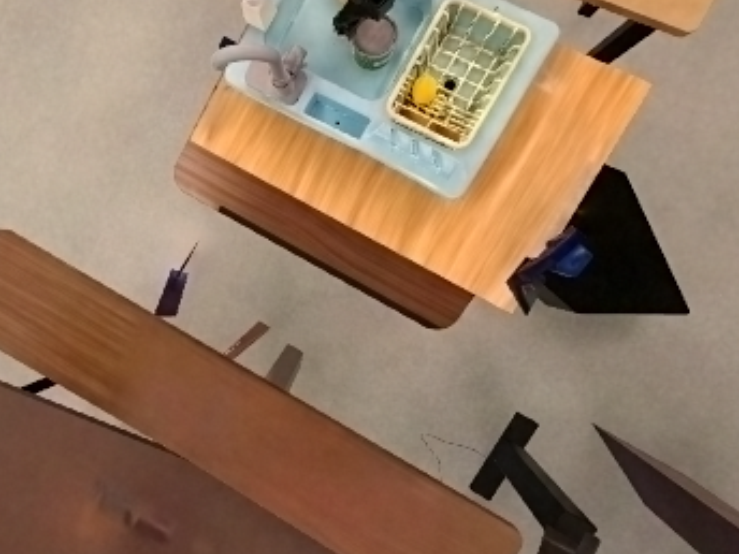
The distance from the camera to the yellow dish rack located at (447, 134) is 79.8 cm.
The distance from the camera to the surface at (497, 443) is 159.0 cm.
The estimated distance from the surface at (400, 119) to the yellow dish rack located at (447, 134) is 8.5 cm.
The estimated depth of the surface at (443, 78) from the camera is 80.6 cm.
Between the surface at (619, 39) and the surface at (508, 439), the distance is 102.5 cm.
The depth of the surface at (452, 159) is 75.1 cm.
